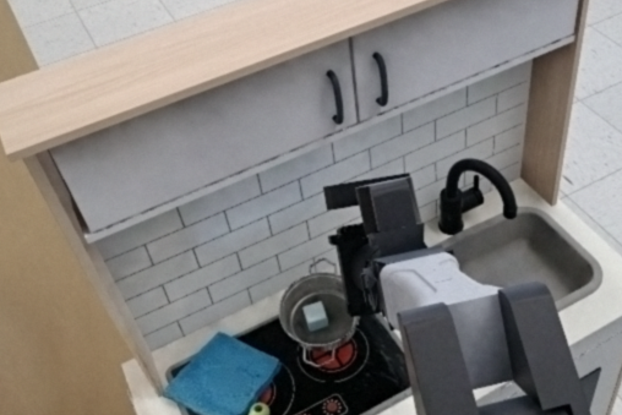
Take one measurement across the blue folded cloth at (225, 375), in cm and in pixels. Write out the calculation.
Actual size ≈ 10.7 cm
Opposite edges: (197, 413), (248, 345)
Size in the image = √((248 - 197)² + (413 - 345)²) = 85 px
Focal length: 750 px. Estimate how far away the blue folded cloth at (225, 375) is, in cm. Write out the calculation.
Distance from the camera = focal length · actual size / size in the image = 750 · 10.7 / 85 = 94.4 cm
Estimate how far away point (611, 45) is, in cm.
252.9
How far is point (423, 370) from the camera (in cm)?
41.9
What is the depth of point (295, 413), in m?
0.894
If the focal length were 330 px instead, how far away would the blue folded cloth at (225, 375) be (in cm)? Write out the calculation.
Distance from the camera = focal length · actual size / size in the image = 330 · 10.7 / 85 = 41.5 cm
